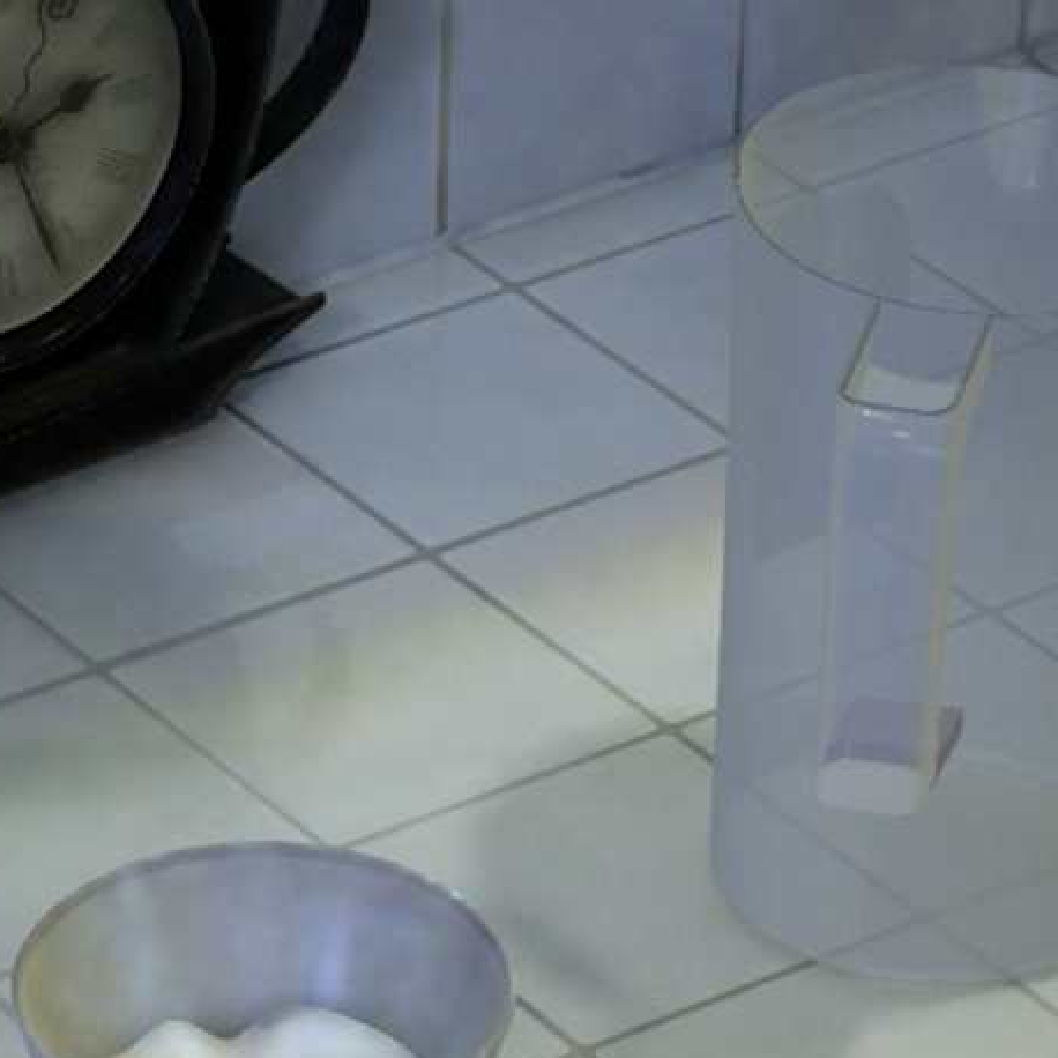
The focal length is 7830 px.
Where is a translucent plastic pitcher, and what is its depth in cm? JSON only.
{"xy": [892, 250], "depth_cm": 203.7}
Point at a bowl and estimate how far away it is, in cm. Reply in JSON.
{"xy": [139, 1015], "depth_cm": 196.1}
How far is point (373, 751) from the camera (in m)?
2.117
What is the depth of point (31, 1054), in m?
1.895
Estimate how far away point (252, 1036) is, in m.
1.967
